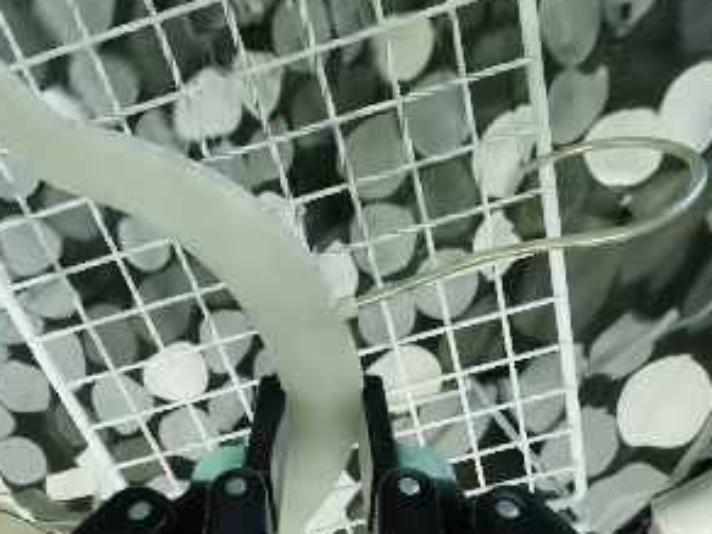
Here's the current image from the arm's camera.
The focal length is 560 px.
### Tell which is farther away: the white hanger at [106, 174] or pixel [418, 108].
Pixel [418, 108]

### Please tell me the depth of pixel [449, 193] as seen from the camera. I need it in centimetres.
42.0 centimetres

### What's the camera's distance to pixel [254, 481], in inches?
4.4 inches

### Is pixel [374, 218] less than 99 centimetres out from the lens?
Yes

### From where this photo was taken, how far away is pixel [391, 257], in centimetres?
42.1 centimetres

